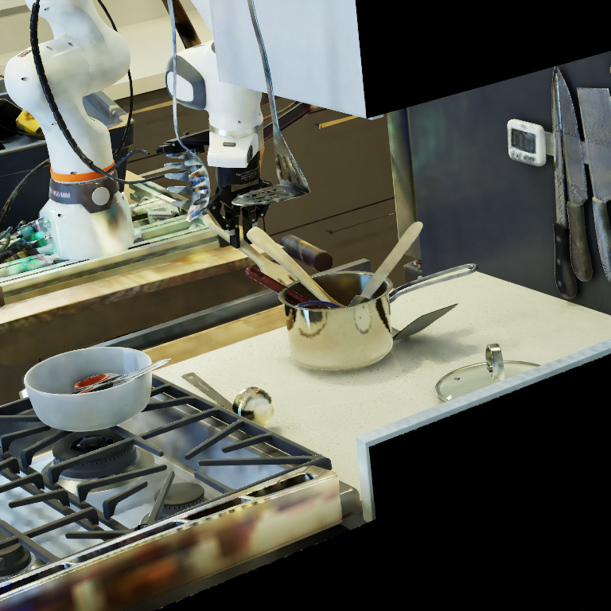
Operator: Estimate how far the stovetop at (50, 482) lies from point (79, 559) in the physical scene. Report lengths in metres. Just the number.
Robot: 0.30
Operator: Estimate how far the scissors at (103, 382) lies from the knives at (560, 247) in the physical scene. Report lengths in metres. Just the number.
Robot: 0.77
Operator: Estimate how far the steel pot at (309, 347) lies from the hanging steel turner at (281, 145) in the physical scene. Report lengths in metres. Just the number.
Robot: 0.58
